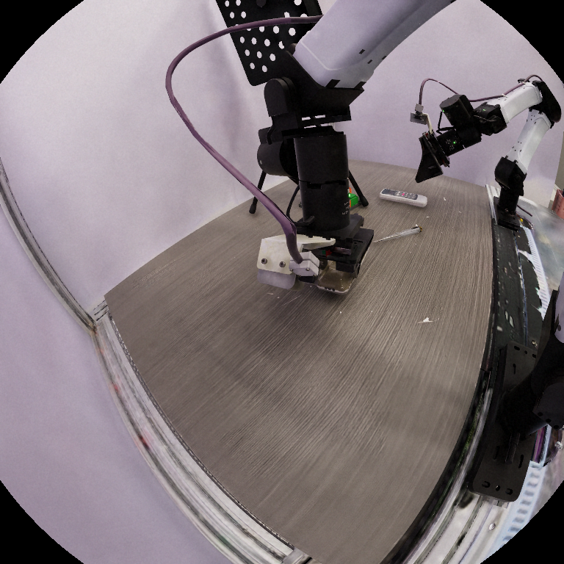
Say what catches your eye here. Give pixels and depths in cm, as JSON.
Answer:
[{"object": "white remote control", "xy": [386, 194], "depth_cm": 58.0}]

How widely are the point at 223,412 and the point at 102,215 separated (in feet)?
1.686

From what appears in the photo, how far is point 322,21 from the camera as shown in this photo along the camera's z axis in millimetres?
103

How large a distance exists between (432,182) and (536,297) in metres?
0.573

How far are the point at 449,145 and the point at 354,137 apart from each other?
64.5 centimetres

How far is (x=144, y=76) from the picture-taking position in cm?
35.5

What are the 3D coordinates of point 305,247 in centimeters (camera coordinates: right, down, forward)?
(2.2, -3.3, 22.0)

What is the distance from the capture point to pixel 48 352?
0.682ft

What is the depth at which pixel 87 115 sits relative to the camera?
1.004ft

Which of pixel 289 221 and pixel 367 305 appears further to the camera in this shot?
pixel 367 305

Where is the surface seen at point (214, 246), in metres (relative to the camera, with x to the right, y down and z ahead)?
(-0.160, -0.084, 0.539)

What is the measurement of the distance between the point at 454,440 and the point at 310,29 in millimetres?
741

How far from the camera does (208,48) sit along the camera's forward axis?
1.399ft

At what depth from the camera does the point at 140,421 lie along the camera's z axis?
0.284 m

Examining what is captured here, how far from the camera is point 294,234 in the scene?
0.459 feet

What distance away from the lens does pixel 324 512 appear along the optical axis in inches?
5.73

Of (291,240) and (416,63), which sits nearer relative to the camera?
(291,240)

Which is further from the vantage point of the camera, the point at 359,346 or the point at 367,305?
the point at 367,305
